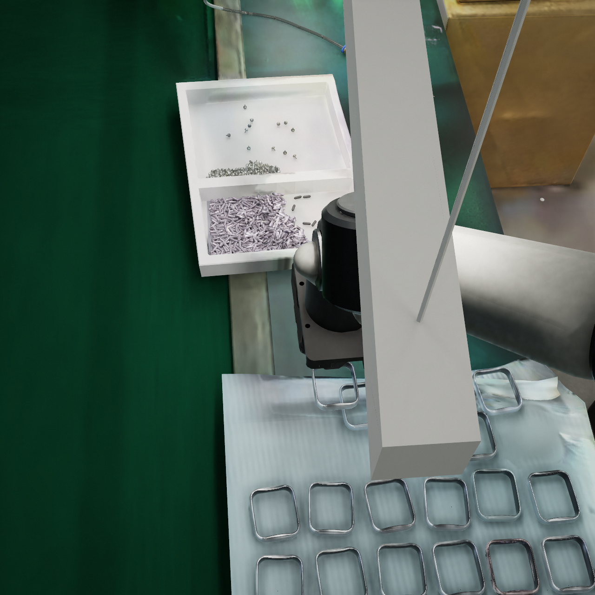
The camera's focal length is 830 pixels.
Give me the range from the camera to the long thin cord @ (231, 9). 109.1 centimeters
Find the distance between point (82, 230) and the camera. 90.3 centimeters
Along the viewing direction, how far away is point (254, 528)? 67.0 centimeters
